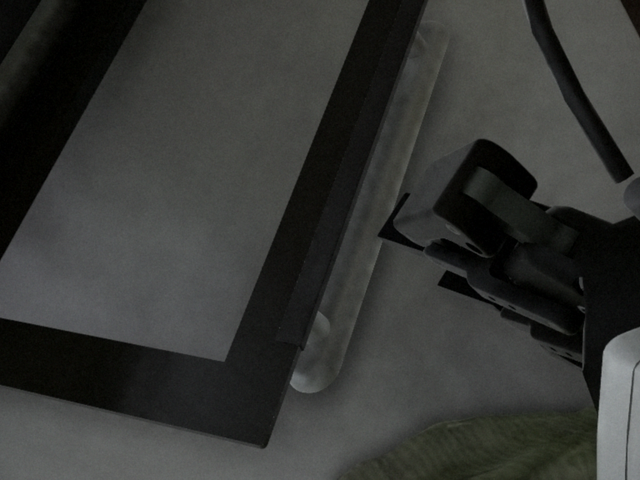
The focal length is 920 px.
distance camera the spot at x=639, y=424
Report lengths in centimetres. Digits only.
16.3
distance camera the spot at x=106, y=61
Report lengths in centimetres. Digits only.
45.0
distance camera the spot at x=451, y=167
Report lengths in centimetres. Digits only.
27.4
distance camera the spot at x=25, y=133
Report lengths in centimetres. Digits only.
43.4
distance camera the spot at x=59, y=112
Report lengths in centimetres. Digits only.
43.7
